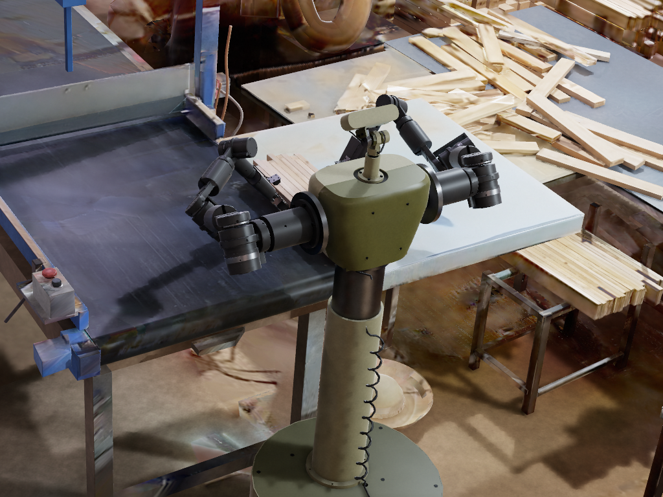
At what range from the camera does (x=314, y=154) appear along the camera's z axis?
434.9cm

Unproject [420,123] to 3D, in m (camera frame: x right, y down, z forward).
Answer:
(0.318, -0.445, 4.609)

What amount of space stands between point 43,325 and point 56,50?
164.5 cm

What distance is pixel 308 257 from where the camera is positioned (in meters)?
3.837

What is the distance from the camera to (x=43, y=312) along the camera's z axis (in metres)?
3.394

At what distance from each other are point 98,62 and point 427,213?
186.4cm

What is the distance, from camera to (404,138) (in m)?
3.979

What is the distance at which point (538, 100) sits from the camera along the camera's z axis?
523.5cm

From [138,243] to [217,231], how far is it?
54.7cm

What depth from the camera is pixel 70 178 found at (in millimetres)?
4106

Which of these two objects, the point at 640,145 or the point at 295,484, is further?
the point at 640,145

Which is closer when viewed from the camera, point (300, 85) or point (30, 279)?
point (30, 279)

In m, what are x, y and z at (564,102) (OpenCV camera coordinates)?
(0.979, -0.612, 5.408)

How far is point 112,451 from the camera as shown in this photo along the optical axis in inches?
145.68

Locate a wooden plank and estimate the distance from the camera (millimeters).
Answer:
(604, 294), 4555 millimeters

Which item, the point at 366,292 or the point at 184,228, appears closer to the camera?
the point at 366,292

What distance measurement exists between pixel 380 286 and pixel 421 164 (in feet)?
1.145

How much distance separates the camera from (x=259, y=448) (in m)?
3.961
